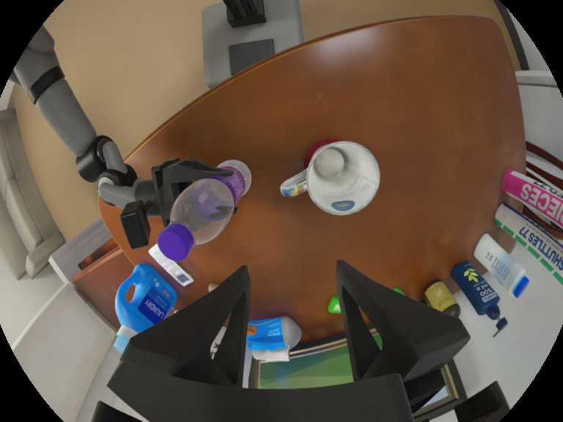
### Tell me the distance from the viewpoint to the dark blue pump bottle at pixel (477, 296). Give it in millimetres. Digits only.
313

### Compared with the point at (153, 214), is the white mug at pixel (345, 169) farther from the camera?
Yes

### Out of the clear water bottle at pixel (200, 198) and the point at (272, 355), which one is the farther away?
point at (272, 355)

### Find the depth of the blue detergent bottle at pixel (149, 306). Give it in millimetres. Digits only.
398

### How much distance separates the camera from the point at (129, 332) in millimetres? Digits only.
316

### Determine the distance from the blue detergent bottle at pixel (149, 306) to the clear water bottle at pixel (200, 198). Give it in millimetres. Digits only.
403

